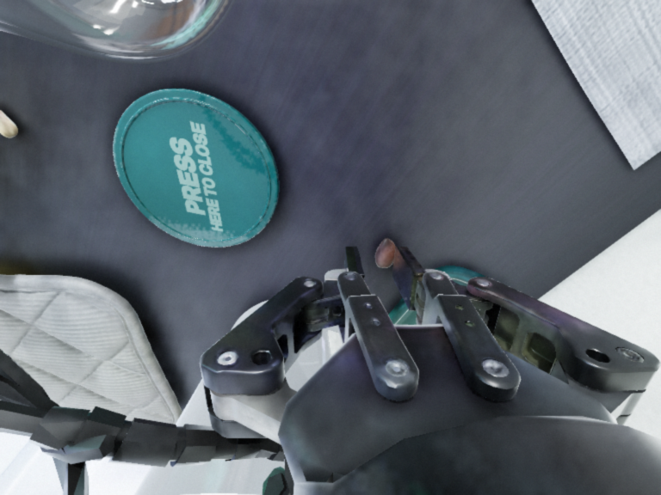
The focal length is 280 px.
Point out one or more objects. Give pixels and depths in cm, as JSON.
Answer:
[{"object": "green round lid", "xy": [218, 187], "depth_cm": 15.5}, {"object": "nut", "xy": [381, 251], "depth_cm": 17.5}]

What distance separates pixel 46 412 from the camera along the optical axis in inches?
2.76

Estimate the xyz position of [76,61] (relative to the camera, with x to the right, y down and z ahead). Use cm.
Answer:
(-11.8, -8.6, 13.0)

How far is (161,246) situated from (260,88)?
12.0 cm

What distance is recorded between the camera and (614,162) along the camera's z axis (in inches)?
5.95

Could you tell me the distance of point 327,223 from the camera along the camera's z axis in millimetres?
174

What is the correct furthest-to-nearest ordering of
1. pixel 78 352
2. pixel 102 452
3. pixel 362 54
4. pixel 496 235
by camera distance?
1. pixel 78 352
2. pixel 496 235
3. pixel 362 54
4. pixel 102 452

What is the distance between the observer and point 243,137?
0.140 metres

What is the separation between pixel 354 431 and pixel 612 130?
0.185 m

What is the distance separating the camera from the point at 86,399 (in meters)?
0.251

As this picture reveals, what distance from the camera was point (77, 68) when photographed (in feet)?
0.431

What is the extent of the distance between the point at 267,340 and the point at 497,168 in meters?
0.148

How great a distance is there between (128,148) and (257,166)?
0.066 metres

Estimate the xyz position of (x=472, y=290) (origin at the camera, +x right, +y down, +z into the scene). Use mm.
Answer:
(61, 18, 120)

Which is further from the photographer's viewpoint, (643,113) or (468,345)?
(643,113)

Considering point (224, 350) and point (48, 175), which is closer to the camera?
point (224, 350)

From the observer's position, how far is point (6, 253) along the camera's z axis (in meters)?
0.190

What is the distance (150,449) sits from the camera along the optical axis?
0.075 m
